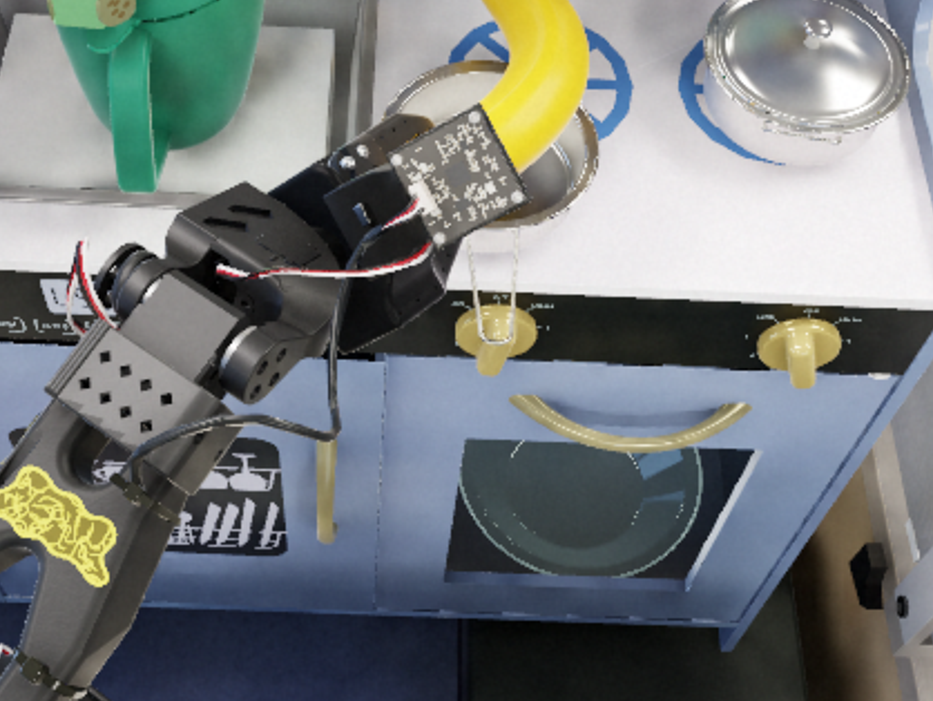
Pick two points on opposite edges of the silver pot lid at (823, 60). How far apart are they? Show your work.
True size ≈ 9.1 cm
Edges: (714, 33), (901, 80)
Size in the image = √((901 - 714)² + (80 - 33)²) = 193 px
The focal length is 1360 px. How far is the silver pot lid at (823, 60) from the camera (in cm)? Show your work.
Depth = focal length × true size / size in the image = 1360 × 9.1 / 193 = 64.1 cm
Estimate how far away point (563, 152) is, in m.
0.66
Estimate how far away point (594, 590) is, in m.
0.92
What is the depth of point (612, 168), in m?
0.66
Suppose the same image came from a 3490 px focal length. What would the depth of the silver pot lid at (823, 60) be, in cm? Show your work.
Depth = focal length × true size / size in the image = 3490 × 9.1 / 193 = 164.6 cm
